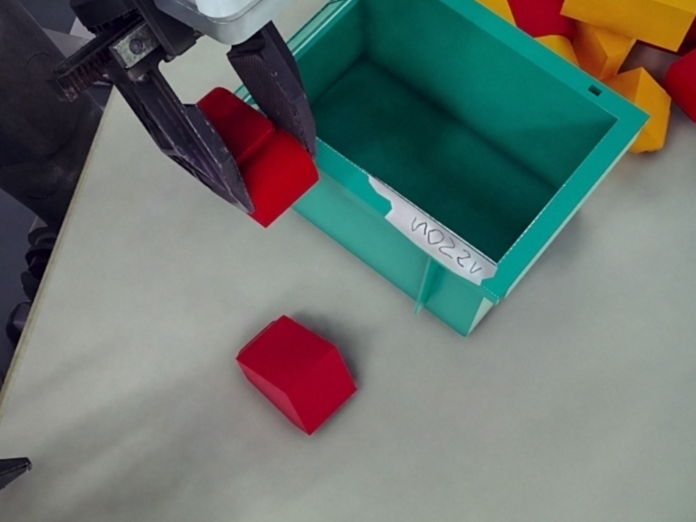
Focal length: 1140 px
Q: distance camera the large red block at column 297, row 382
Answer in cm. Round it. Leave out the unit.
A: 50
Q: How far does the camera sit from the teal bin at column 418, row 90? Answer in cm. Round it. Leave out the unit.
A: 61
Q: What is the true 3D distance from the large red block at column 297, row 382 to point column 86, row 4? Answer in cm. Round it. Leave out the unit.
A: 19
Q: Point column 17, row 399 and the teal bin at column 418, row 90: distance? Answer in cm. Round it. Leave out the unit.
A: 26
